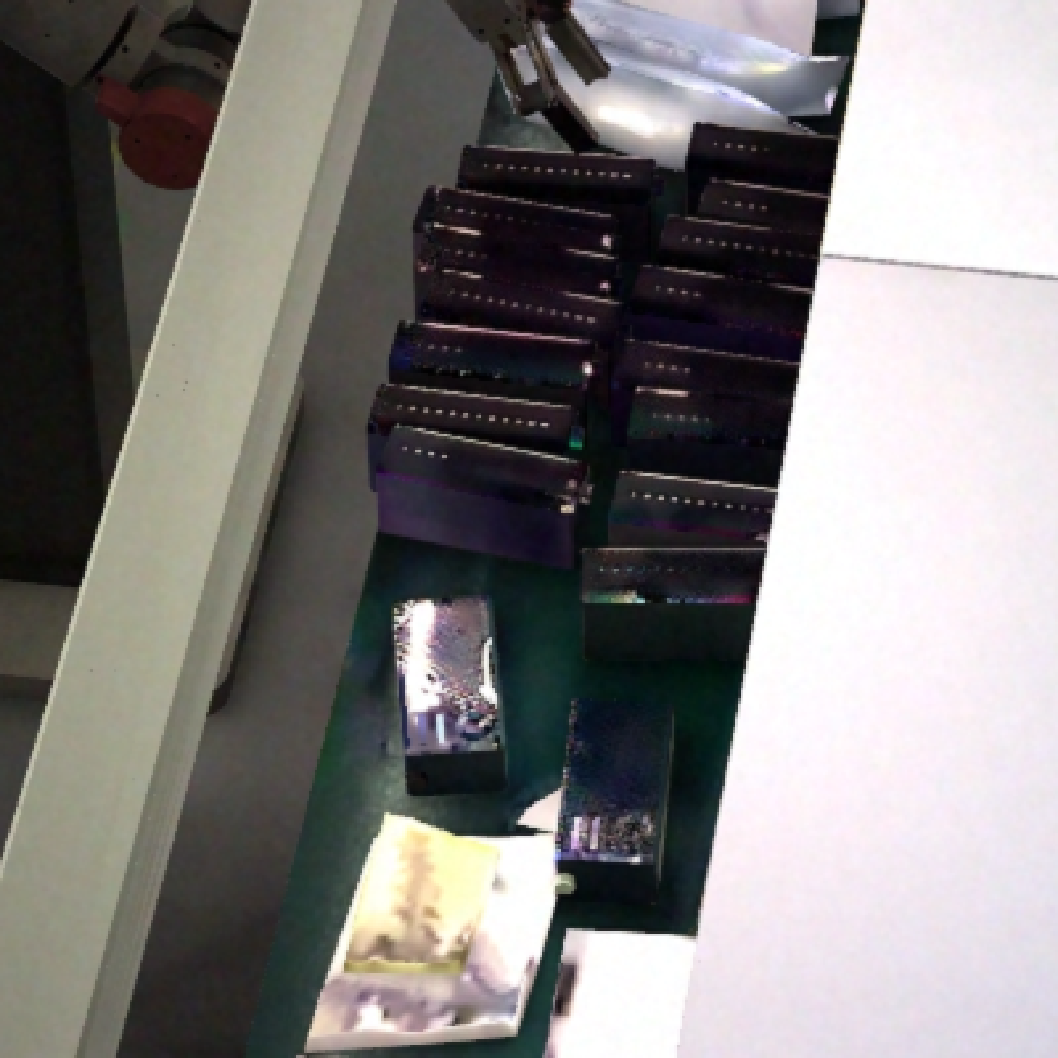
Check whether the black rectangular box near (450, 728) measures more than 0.17 feet from side to side. Answer yes or no. -> yes
Between the black rectangular box near (450, 728) and the slim black box near (559, 316), how far is it? Answer in feet. -> 1.3 feet
How far does the camera sit from the slim black box near (559, 316)? Answer in feet. -> 14.5 feet
